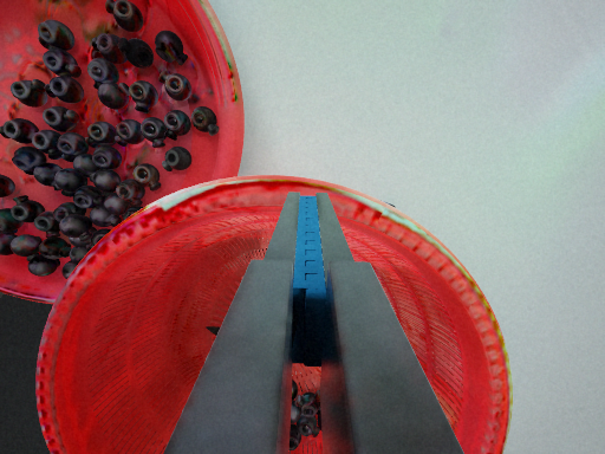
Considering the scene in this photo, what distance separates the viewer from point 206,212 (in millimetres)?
118

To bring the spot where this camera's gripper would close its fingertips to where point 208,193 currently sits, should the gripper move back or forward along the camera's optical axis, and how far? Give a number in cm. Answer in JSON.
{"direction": "forward", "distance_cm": 2.7}

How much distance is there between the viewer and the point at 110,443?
167 millimetres

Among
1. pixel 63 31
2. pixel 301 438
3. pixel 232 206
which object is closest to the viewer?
pixel 232 206

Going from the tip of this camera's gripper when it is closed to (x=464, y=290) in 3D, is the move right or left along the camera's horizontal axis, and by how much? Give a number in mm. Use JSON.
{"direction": "right", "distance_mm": 74}

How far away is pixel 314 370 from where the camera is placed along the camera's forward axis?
0.226 m

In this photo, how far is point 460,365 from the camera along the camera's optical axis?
154 millimetres

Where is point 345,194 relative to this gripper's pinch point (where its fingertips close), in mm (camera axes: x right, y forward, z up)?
(17, 29, 11)

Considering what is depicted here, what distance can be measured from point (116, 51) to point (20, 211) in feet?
0.435

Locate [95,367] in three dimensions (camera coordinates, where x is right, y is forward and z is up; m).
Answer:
(-0.123, 0.162, -0.083)

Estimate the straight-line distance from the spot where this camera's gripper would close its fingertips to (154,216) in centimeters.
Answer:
7.3

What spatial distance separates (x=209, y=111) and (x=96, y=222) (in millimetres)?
113

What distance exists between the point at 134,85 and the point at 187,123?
38 millimetres

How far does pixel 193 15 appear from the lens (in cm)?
16.0

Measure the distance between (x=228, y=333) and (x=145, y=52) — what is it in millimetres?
212

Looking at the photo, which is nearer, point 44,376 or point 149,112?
point 44,376

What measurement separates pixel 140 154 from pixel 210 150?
5.2 cm

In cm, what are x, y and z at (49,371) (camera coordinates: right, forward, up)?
(-12.8, 13.8, -7.3)

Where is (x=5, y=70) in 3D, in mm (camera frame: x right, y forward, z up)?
(-205, 188, 108)

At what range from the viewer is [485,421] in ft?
0.466

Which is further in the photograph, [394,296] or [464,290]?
[394,296]

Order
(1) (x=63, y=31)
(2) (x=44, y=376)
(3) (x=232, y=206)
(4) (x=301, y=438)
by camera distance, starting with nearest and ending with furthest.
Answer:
(3) (x=232, y=206), (2) (x=44, y=376), (1) (x=63, y=31), (4) (x=301, y=438)

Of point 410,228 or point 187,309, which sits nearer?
point 410,228

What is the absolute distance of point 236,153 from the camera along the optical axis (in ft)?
0.570

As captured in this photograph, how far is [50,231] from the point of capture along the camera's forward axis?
19.7 centimetres

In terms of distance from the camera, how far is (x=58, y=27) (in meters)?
0.170

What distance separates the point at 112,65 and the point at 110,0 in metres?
0.036
